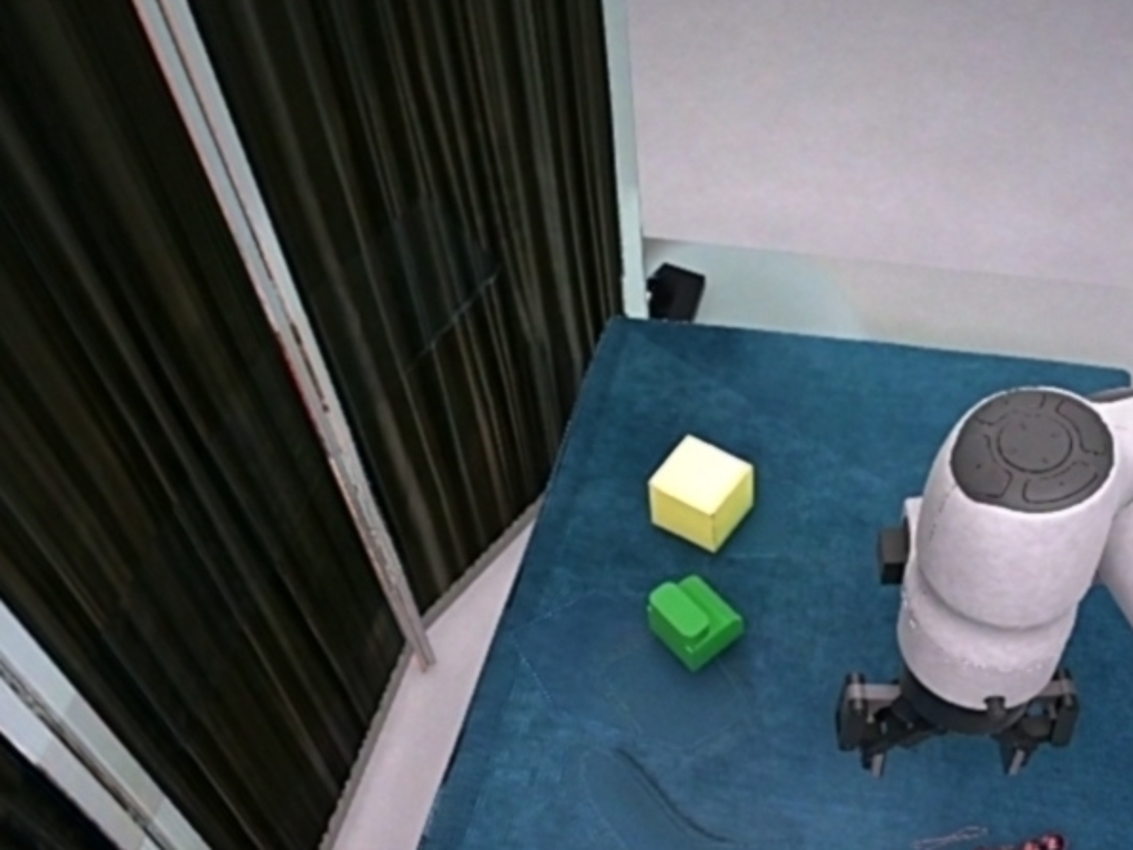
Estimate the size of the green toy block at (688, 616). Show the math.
Physical span ≈ 8.4 cm
Edges: (659, 587), (722, 650)
Span in pixels = √((722 - 659)² + (650 - 587)²) = 89 px
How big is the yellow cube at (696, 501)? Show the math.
Physical span ≈ 9.5 cm
Edges: (680, 536), (721, 450)
Span in pixels = √((721 - 680)² + (536 - 450)²) = 95 px
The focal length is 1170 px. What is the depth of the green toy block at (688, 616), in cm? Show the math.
Distance from the camera = focal length · physical span / span in pixels = 1170 · 8.4 / 89 = 110.4 cm
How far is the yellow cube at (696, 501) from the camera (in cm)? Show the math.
Distance from the camera = focal length · physical span / span in pixels = 1170 · 9.5 / 95 = 117.0 cm
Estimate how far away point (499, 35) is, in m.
1.409
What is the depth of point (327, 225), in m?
1.322
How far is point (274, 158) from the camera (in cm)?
122.1
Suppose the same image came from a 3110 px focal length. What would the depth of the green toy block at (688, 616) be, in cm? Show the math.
Distance from the camera = focal length · physical span / span in pixels = 3110 · 8.4 / 89 = 293.5 cm
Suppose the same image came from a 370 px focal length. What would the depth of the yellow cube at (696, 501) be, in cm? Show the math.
Distance from the camera = focal length · physical span / span in pixels = 370 · 9.5 / 95 = 37.0 cm
